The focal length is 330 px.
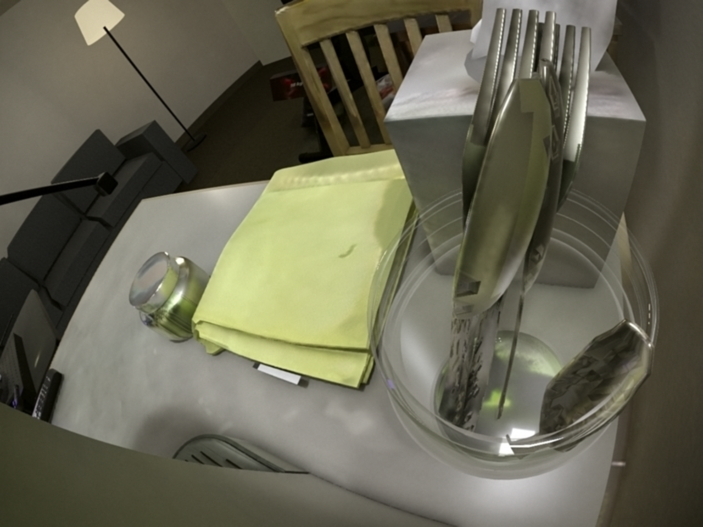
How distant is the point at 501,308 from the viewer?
97 mm

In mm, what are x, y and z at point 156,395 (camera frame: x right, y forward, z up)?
(-192, 271, -130)

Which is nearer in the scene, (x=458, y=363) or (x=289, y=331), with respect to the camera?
(x=458, y=363)

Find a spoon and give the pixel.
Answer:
[526,122]

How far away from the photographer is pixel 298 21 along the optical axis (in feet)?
1.813

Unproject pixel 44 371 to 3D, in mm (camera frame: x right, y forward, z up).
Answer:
(-680, 484, -239)

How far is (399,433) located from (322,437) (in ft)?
0.169

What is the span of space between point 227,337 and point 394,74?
0.590 m

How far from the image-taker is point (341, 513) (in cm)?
11.5

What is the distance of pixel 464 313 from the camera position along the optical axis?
7.4cm

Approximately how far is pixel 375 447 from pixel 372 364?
0.054 meters

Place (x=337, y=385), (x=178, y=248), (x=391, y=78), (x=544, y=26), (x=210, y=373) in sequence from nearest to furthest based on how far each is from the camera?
(x=544, y=26)
(x=337, y=385)
(x=210, y=373)
(x=178, y=248)
(x=391, y=78)

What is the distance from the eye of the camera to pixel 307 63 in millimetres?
621

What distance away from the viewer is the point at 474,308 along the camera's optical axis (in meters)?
0.072

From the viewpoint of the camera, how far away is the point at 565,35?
0.221 ft

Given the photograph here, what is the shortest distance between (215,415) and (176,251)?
9.69 inches

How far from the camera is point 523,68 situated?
0.068 m

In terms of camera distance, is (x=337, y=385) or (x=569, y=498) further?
(x=337, y=385)

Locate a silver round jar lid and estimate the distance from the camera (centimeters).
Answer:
[148, 289], 26.3 centimeters
